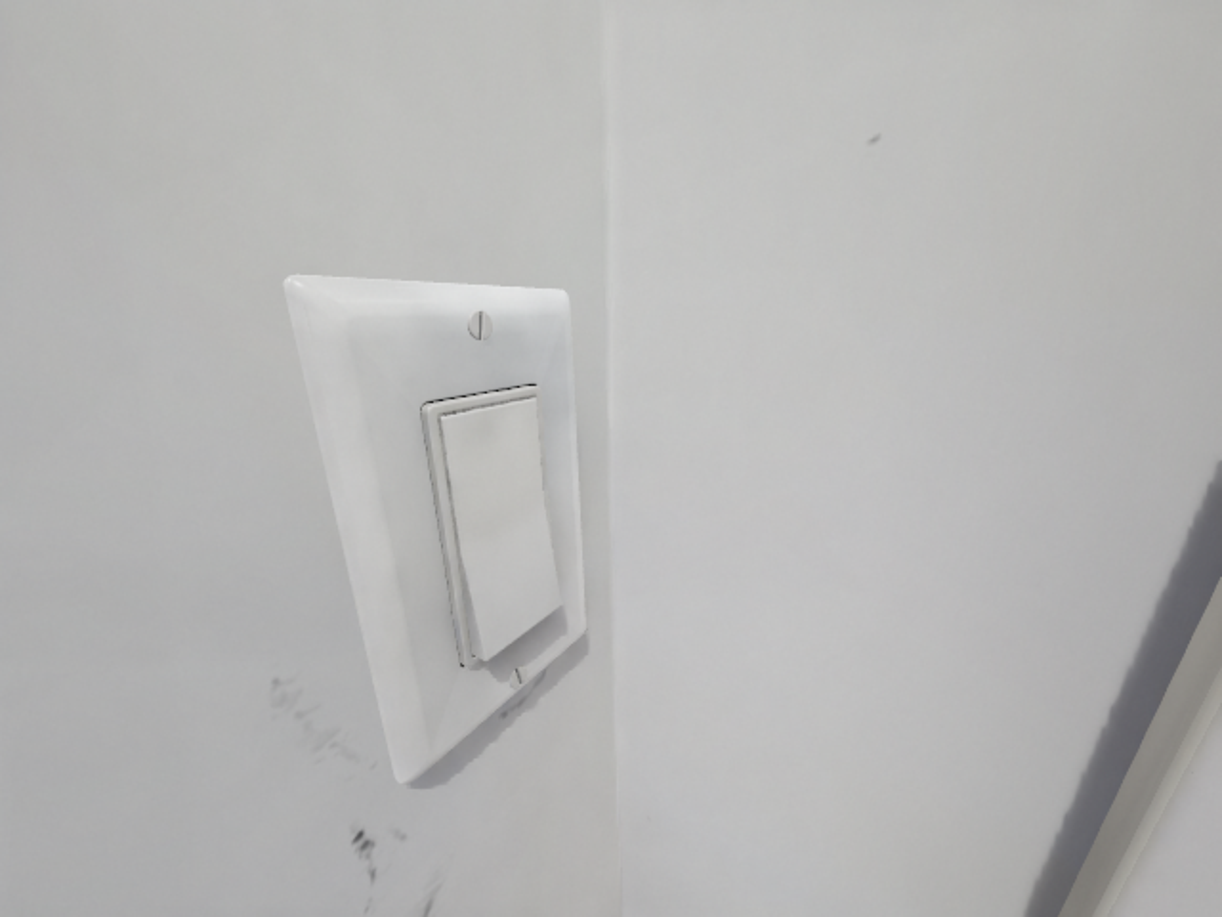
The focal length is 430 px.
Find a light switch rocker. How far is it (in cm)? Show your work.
Pixel: (491, 547)
Opposite edges: (486, 405), (519, 637)
Size in the image = √((519 - 486)² + (637 - 405)²) = 234 px
Real size ≈ 6.2 cm
Distance from the camera = focal length · real size / size in the image = 430 · 6.2 / 234 = 11.4 cm
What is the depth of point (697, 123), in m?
0.113
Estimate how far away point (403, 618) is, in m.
0.095
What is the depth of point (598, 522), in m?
0.160
